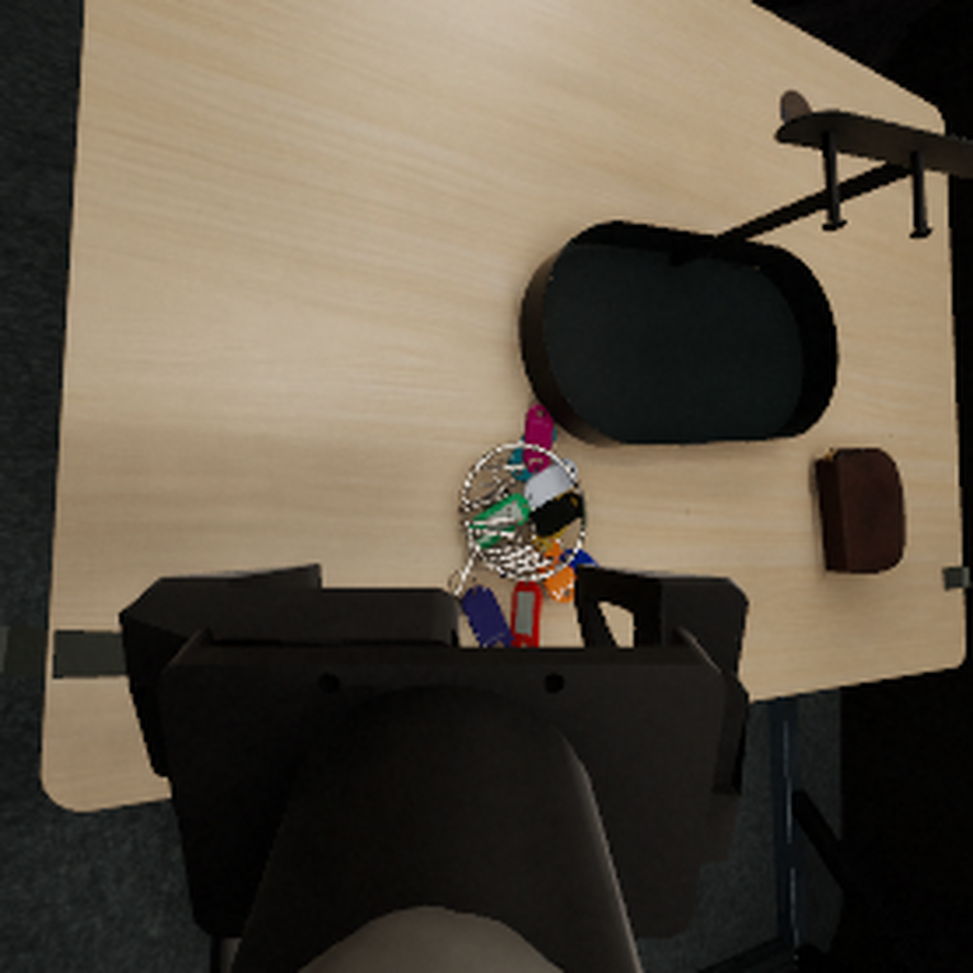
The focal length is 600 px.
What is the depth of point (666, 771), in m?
0.111
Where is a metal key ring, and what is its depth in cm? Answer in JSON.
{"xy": [554, 572], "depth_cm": 38.2}
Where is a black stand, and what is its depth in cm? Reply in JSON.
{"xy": [747, 313], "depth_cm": 49.3}
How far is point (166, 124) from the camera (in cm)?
31.1
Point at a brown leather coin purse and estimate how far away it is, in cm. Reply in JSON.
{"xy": [859, 505], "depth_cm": 50.5}
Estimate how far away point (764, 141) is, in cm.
51.9
